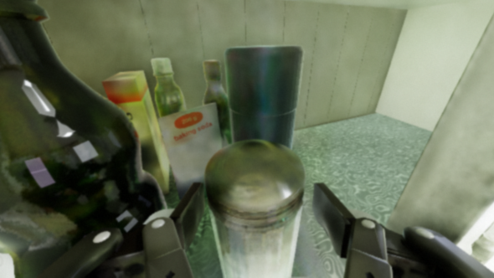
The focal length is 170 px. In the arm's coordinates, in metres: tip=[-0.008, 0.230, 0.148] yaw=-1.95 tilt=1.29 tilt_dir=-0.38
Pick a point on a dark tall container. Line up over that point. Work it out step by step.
Dark tall container: at (269, 112)
Spot straight below the gripper: (258, 267)
Error right in the image ≈ 0.014 m
Error up in the image ≈ 0.071 m
Image right, in the arm's axes = (cos(yaw), sin(yaw)) = (cos(-1.95), sin(-1.95)) = (-0.370, -0.929)
Image up, in the arm's axes = (-sin(yaw), cos(yaw)) = (0.929, -0.370)
Move = error right * image right + error up * image up = 0.014 * (-0.370, -0.929) + 0.071 * (0.929, -0.370) = (0.061, -0.039) m
New position = tip + move = (-0.008, 0.230) + (0.061, -0.039) = (0.053, 0.191) m
Distance to move = sqrt(0.061^2 + (-0.039)^2) = 0.072 m
Lined up before moving (within 0.02 m)? 0.072 >= 0.02, so no
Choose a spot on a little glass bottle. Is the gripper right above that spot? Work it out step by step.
Little glass bottle: at (168, 99)
Spot straight below the gripper: (258, 267)
Error right in the image ≈ -0.123 m
Error up in the image ≈ 0.144 m
Image right, in the arm's axes = (cos(yaw), sin(yaw)) = (cos(-1.95), sin(-1.95)) = (-0.370, -0.929)
Image up, in the arm's axes = (-sin(yaw), cos(yaw)) = (0.929, -0.370)
Move = error right * image right + error up * image up = -0.123 * (-0.370, -0.929) + 0.144 * (0.929, -0.370) = (0.179, 0.061) m
New position = tip + move = (-0.008, 0.230) + (0.179, 0.061) = (0.171, 0.291) m
Distance to move = sqrt(0.179^2 + 0.061^2) = 0.189 m
Lined up (within 0.02 m)? 0.189 >= 0.02, so no
